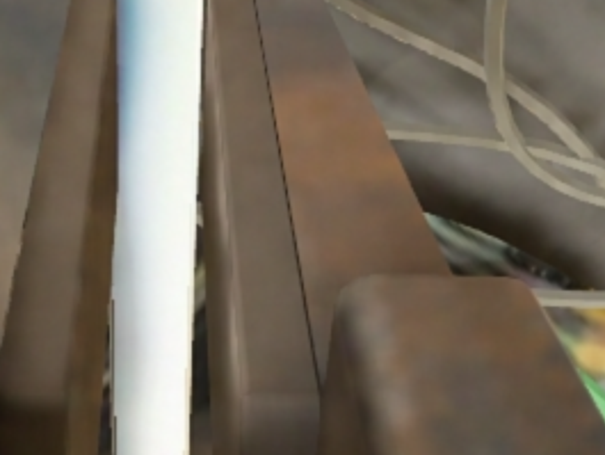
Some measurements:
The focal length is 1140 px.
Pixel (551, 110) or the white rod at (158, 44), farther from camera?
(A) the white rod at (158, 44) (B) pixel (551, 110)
(B) pixel (551, 110)
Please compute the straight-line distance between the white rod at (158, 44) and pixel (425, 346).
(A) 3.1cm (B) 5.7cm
(B) 5.7cm
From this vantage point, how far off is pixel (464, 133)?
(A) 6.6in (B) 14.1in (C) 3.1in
(A) 6.6in
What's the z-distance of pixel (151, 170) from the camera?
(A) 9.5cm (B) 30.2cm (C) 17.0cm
(A) 9.5cm
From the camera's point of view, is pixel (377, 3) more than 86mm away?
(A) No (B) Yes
(B) Yes
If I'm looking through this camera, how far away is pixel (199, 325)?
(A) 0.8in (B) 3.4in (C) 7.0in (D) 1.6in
(C) 7.0in
